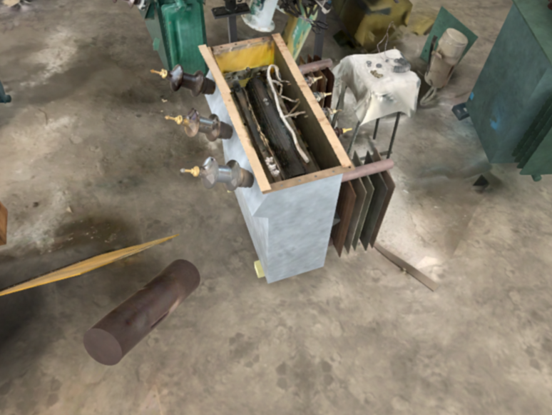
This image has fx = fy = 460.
[INFO] the surface at (116, 233) camera distance: 281 cm
[INFO] the white cloth located at (376, 106) camera depth: 265 cm
[INFO] the long yellow strip located at (85, 263) distance from viewpoint: 231 cm
[INFO] the surface at (421, 240)-to-surface at (358, 140) depth gap: 49 cm
[INFO] depth at the surface at (439, 139): 338 cm
[INFO] more distant of the surface at (250, 56) / the surface at (104, 144): the surface at (104, 144)
[INFO] range to the surface at (274, 78): 249 cm
[INFO] distance the white cloth located at (376, 106) to the surface at (439, 139): 96 cm
